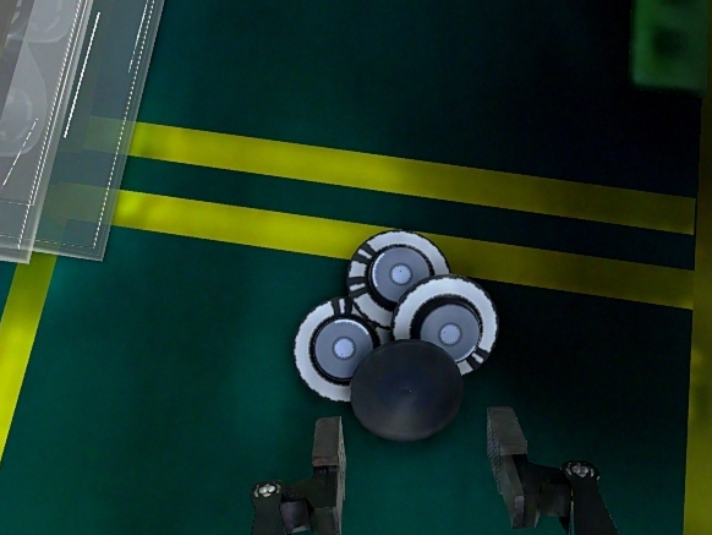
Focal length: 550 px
Which of point (562,531) or point (201,55) is the shorter distance from the camera?
=> Point (562,531)
Need depth of point (155,134) from the camera.
=> Approx. 9.3 in
How far is it from point (270,332) over to point (465,87)?
=> Approx. 5.1 in
If I'm looking through this camera, how far away is point (36,261)?
=> Approx. 8.9 in
What's the camera's distance to point (465,87)?
=> Approx. 9.2 in
distance point (562,531) and point (155,134)
=> Approx. 8.8 in
